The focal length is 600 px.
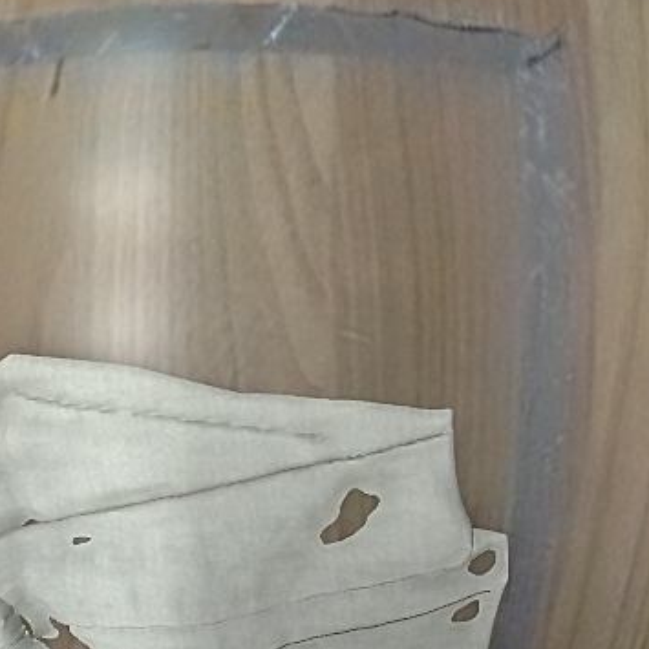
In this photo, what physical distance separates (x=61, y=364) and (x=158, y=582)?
0.08 meters

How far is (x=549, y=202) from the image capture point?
0.19 metres

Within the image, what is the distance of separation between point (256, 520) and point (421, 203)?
11.0 cm

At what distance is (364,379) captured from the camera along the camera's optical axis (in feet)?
0.60

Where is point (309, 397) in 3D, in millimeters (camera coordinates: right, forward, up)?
(-4, 181, -22)

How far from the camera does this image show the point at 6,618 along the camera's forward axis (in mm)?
168

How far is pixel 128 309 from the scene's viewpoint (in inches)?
6.92

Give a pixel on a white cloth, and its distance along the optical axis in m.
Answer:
[225,523], 0.175 m

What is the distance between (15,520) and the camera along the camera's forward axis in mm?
171

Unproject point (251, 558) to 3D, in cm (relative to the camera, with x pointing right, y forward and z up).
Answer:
(-2.3, 17.5, -7.3)

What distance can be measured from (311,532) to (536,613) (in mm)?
91

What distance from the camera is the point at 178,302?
6.97 inches

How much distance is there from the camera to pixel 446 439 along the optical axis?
0.18m

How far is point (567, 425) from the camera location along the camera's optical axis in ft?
0.62

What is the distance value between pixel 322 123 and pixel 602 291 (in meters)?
0.11
